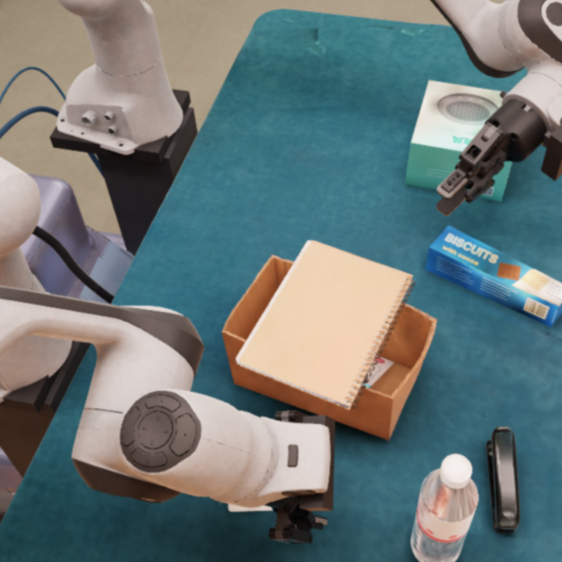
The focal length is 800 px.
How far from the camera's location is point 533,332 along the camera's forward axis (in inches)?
46.09

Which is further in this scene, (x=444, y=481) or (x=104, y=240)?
(x=104, y=240)

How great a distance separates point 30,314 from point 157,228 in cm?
64.5

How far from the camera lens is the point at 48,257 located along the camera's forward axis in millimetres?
1339

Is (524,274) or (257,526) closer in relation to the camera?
(257,526)

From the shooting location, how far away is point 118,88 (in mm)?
1351

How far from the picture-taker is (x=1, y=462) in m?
1.471

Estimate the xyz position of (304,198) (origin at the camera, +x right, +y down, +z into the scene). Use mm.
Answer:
(40, -140, 1358)

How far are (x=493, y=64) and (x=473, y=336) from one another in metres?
0.396

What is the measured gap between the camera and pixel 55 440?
110.9 cm

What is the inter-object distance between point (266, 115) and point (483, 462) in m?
0.760

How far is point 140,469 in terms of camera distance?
2.252 ft

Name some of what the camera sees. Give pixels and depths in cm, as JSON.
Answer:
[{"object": "brown spiral notebook", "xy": [316, 338], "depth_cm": 100.4}, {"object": "blue cookie box", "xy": [474, 274], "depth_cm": 119.3}, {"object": "black stapler", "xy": [505, 518], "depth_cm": 96.8}, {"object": "clear water bottle", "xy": [441, 523], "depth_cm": 85.0}]

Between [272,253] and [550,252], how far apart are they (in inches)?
17.49

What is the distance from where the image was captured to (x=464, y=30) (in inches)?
44.94

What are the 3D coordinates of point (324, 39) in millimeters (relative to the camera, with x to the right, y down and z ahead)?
(88, -492, 1625)

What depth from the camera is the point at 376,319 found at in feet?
3.335

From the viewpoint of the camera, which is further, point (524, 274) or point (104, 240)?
point (104, 240)
